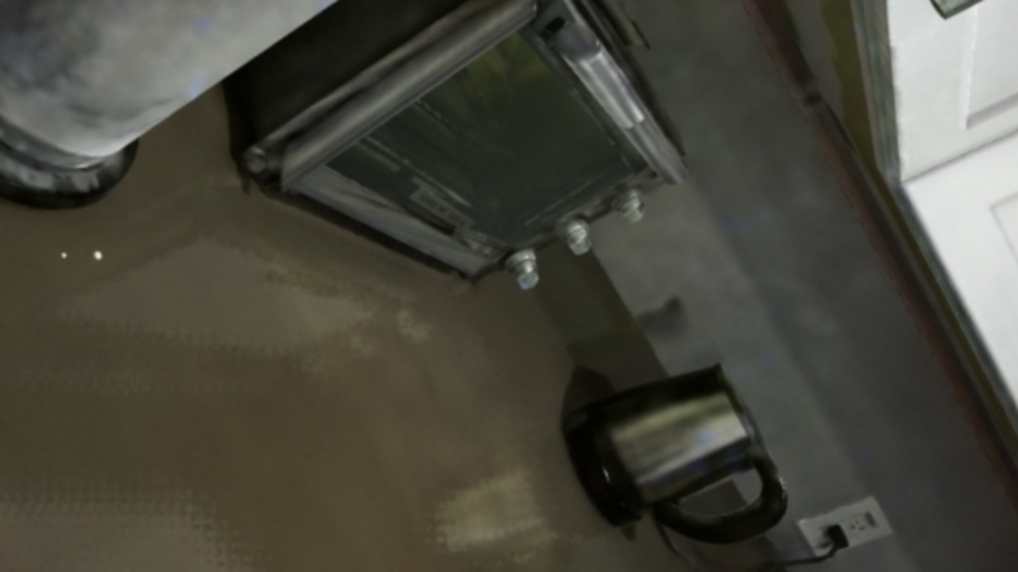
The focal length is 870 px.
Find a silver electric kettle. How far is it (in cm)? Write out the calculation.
Location: (661, 427)
Endpoints: (619, 494), (758, 428)
Size in the image = sqrt((758 - 619)^2 + (494 - 428)^2) = 154 px
Actual size ≈ 17.2 cm
Distance = focal length * actual size / size in the image = 870 * 17.2 / 154 = 97.2 cm
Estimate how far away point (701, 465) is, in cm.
97.1
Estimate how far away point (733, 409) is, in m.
0.965
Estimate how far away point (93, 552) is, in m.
0.387
